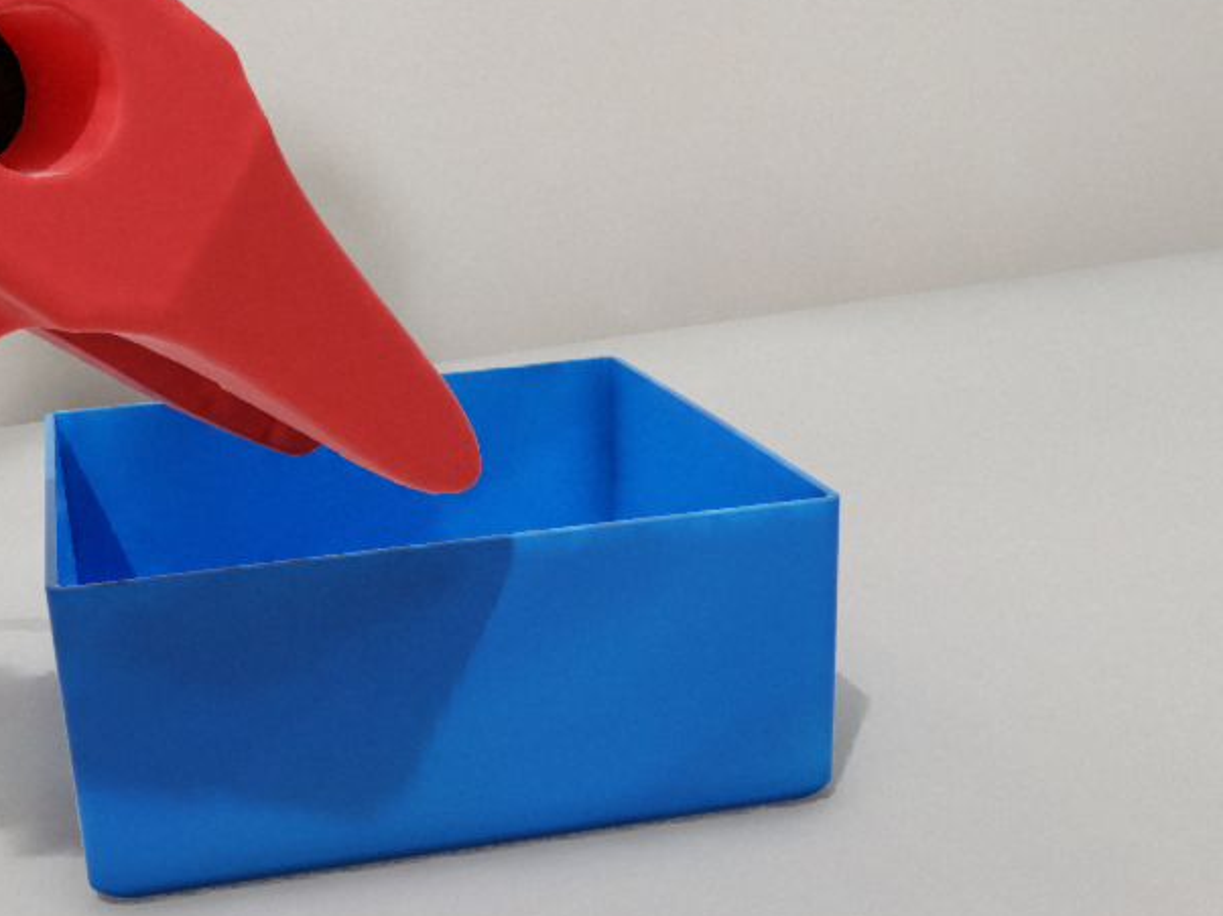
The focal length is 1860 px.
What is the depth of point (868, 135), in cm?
62.8
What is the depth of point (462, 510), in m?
0.35
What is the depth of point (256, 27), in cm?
53.5
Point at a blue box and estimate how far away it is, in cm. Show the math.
Location: (417, 648)
Endpoints: (54, 659), (838, 579)
Size in pixels = sqrt((838 - 54)**2 + (659 - 579)**2) = 788 px
True size ~ 10.6 cm
Depth = focal length * true size / size in pixels = 1860 * 10.6 / 788 = 25.0 cm
